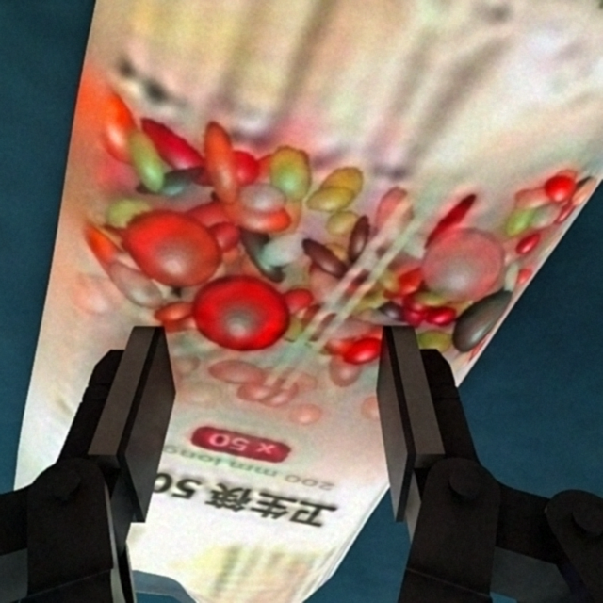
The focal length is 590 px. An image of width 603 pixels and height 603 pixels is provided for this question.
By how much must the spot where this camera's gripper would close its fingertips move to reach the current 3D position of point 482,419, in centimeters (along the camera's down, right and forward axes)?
(2.2, 6.3, 4.9)

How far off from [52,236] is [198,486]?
0.257ft

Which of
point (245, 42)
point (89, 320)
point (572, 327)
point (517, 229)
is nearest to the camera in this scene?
point (245, 42)

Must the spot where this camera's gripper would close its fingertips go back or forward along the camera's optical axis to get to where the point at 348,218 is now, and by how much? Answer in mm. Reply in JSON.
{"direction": "back", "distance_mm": 21}

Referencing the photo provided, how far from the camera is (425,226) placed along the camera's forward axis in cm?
11.8

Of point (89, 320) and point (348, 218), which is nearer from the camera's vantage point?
point (348, 218)

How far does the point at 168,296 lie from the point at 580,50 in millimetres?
90

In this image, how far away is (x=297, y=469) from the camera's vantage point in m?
0.16

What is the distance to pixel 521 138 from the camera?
0.11m

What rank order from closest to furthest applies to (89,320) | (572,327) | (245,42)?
(245,42), (89,320), (572,327)

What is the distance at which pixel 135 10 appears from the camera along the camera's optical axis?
0.10m

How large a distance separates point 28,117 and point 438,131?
0.280 feet

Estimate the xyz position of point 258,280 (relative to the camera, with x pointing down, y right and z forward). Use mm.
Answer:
(-4, -9, 125)

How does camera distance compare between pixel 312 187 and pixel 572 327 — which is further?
pixel 572 327

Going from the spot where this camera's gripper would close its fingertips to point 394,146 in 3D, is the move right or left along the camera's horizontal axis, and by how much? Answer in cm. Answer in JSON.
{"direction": "right", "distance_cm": 2.3}

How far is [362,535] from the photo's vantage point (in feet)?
0.73

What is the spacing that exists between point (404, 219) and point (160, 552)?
136mm

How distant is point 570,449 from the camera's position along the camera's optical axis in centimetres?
19.5

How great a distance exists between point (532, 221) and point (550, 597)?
0.07 m

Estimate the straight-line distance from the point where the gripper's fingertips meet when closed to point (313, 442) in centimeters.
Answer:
3.1

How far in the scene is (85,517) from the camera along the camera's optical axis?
9.4cm

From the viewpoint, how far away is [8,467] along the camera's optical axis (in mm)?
197

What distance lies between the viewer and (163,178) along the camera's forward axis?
112 mm

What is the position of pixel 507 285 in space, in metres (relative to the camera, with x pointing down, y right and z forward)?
(-0.004, 0.045, 0.131)

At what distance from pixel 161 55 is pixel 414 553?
0.09 meters

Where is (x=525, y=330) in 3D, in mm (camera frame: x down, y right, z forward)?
(8, 62, 164)
